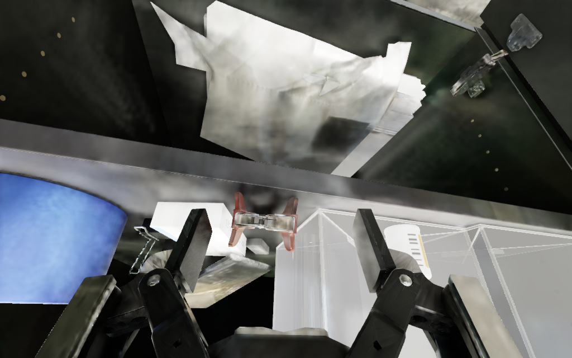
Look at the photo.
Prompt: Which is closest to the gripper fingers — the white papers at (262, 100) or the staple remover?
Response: staple remover

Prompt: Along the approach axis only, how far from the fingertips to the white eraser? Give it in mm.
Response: 63

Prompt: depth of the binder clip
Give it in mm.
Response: 216

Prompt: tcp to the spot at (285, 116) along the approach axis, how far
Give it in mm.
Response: 363

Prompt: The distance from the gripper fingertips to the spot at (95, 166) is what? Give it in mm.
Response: 116

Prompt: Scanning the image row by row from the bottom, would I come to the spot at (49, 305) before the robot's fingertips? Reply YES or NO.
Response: YES

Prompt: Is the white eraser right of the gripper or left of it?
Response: left

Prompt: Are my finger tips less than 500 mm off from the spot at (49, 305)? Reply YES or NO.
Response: YES

